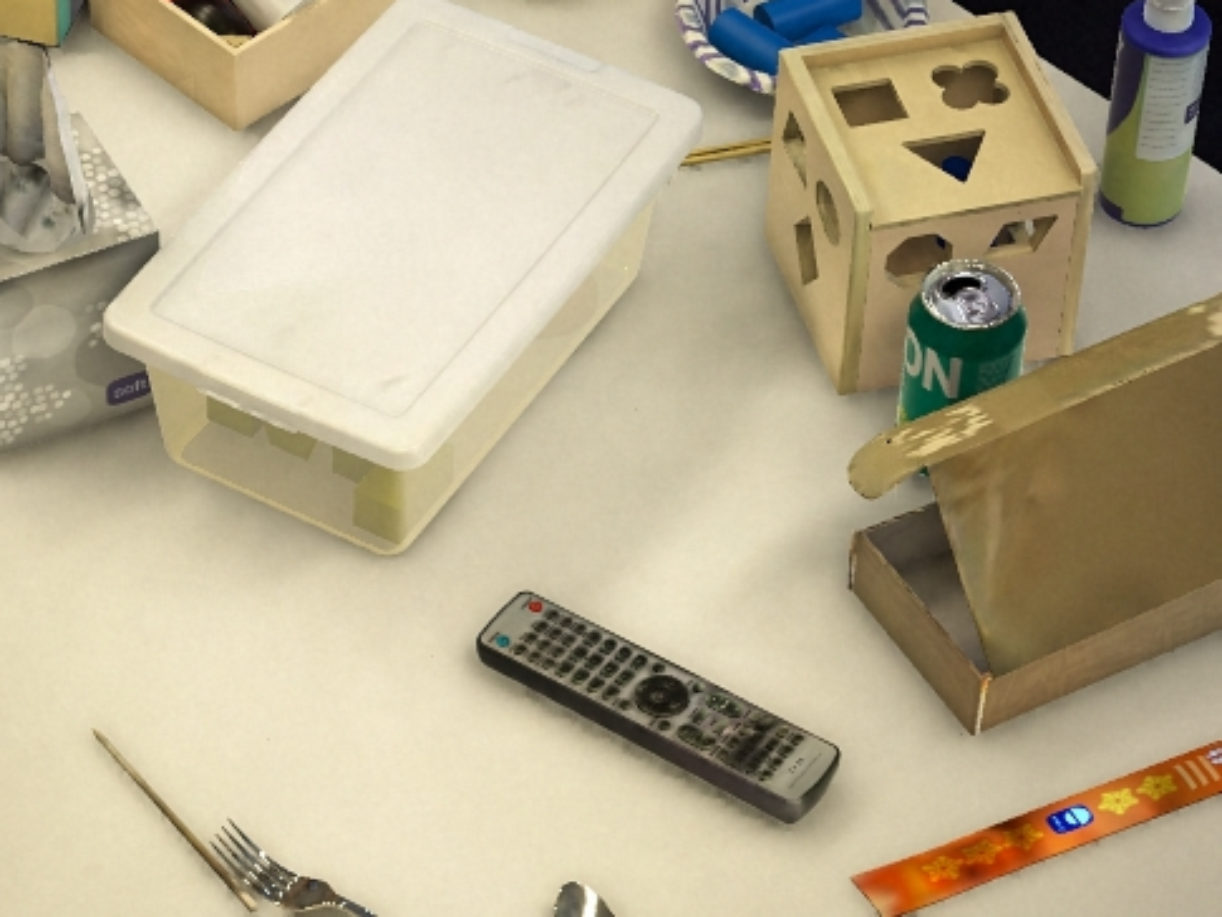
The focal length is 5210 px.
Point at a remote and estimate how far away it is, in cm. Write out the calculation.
Position in the image: (573, 676)
Edges: (489, 620), (825, 792)
Size in pixels = √((825 − 489)² + (792 − 620)²) = 377 px
Real size ≈ 20.9 cm
Distance from the camera = focal length × real size ÷ size in pixels = 5210 × 20.9 ÷ 377 = 288.8 cm
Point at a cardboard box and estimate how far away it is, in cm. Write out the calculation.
Position in the image: (1112, 517)
Edges: (1009, 380), (1129, 667)
Size in pixels = √((1129 − 1009)² + (667 − 380)²) = 311 px
Real size ≈ 16.6 cm
Distance from the camera = focal length × real size ÷ size in pixels = 5210 × 16.6 ÷ 311 = 278.1 cm
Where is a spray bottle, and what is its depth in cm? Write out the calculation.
Position in the image: (1155, 157)
Edges: (1109, 108), (1196, 120)
Size in pixels = √((1196 − 1109)² + (120 − 108)²) = 88 px
Real size ≈ 5.0 cm
Distance from the camera = focal length × real size ÷ size in pixels = 5210 × 5.0 ÷ 88 = 296.0 cm
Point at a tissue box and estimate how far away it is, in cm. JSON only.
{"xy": [54, 212], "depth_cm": 285.0}
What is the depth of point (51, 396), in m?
2.87
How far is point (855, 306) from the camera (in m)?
2.88
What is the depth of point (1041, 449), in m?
2.73
